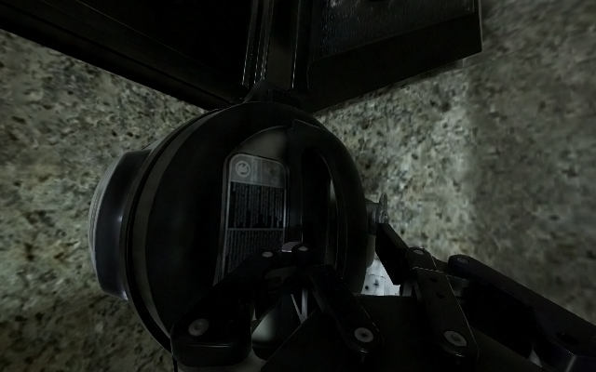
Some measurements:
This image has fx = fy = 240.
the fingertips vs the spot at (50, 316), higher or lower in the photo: Higher
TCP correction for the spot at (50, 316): Left by 11.8 in / down by 5.0 in
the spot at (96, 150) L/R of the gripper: Left
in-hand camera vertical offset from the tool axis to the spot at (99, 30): Up by 6.7 in
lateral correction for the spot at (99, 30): Left
